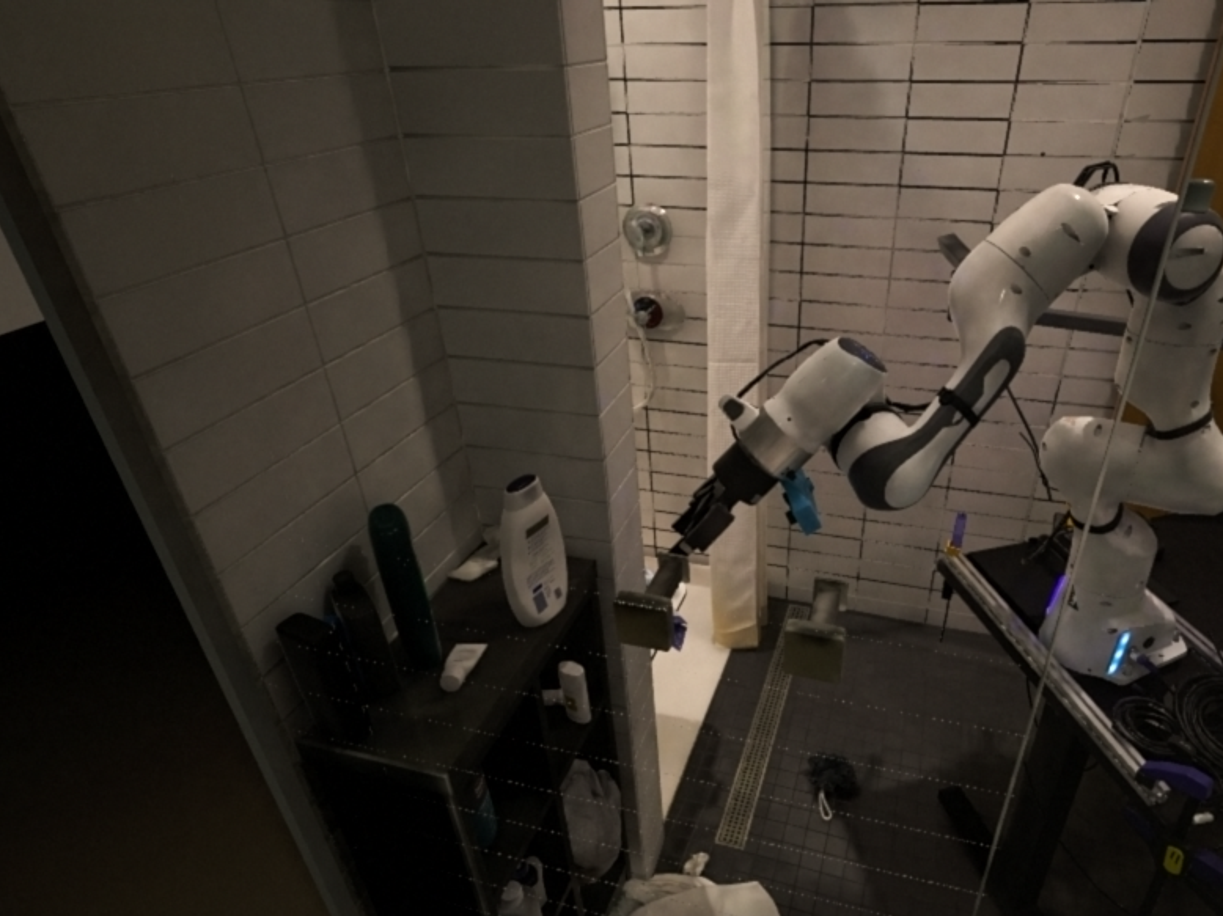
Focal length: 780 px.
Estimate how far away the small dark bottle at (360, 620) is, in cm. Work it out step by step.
Real size ≈ 17.5 cm
Endpoints: (341, 570), (389, 695)
Apparent size = sqrt((389 - 341)^2 + (695 - 570)^2) = 134 px
Depth = focal length * real size / apparent size = 780 * 17.5 / 134 = 101.9 cm
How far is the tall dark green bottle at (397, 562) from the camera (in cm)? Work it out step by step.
Real size ≈ 21.1 cm
Endpoints: (380, 504), (425, 655)
Apparent size = sqrt((425 - 380)^2 + (655 - 504)^2) = 158 px
Depth = focal length * real size / apparent size = 780 * 21.1 / 158 = 104.2 cm
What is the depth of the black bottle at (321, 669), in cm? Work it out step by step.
Real size ≈ 15.9 cm
Endpoints: (298, 613), (349, 735)
Apparent size = sqrt((349 - 298)^2 + (735 - 613)^2) = 132 px
Depth = focal length * real size / apparent size = 780 * 15.9 / 132 = 94.0 cm
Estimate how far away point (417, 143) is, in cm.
99.6
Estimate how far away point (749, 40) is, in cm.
159.7
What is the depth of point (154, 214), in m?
0.707
